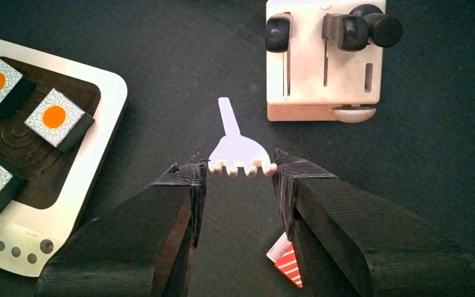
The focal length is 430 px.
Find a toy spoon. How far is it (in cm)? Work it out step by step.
Location: (347, 112)
Endpoints: (330, 113), (374, 113)
Size in the image = 374 - 330 = 44 px
True size: about 2.8 cm
Distance = focal length * true size / size in the image = 430 * 2.8 / 44 = 27.4 cm
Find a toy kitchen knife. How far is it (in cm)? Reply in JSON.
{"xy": [350, 38], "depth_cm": 20.8}
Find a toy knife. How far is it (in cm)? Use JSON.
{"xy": [279, 22], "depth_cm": 21.3}
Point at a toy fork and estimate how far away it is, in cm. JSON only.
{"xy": [226, 155], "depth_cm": 15.9}
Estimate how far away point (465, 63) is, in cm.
37.8
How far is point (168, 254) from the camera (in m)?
0.087
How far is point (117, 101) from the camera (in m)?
0.361
